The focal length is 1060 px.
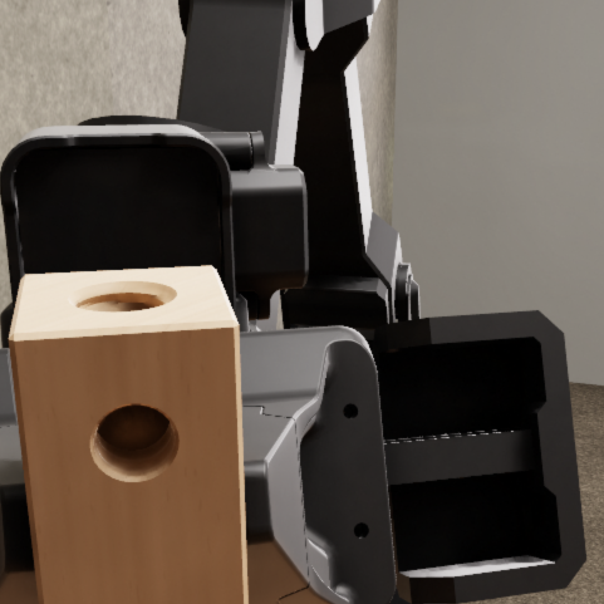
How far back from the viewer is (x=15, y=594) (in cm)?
15.0

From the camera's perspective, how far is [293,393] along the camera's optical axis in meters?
0.202

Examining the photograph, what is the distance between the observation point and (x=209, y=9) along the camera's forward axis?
16.14 inches

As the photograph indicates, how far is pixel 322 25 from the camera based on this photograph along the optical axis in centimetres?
44.2

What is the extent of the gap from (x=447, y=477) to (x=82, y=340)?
12.2 centimetres

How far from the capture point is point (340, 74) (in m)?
0.533

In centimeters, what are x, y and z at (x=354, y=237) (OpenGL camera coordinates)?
(3.2, 3.8, -63.9)

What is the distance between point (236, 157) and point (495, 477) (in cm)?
9.6

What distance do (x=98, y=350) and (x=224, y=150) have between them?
0.426 feet

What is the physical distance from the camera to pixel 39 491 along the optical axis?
0.132 m

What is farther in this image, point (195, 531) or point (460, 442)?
point (460, 442)

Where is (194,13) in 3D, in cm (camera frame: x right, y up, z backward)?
(-3.9, 10.7, -41.1)

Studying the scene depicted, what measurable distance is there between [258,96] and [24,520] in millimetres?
280

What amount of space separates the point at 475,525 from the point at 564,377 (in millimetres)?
41

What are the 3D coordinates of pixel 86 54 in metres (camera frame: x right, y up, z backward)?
(-0.260, 0.300, -1.351)

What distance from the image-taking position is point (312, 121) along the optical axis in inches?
22.19

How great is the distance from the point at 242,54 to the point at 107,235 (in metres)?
0.183

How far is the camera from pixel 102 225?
0.238 m

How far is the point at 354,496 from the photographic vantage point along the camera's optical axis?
0.694 feet
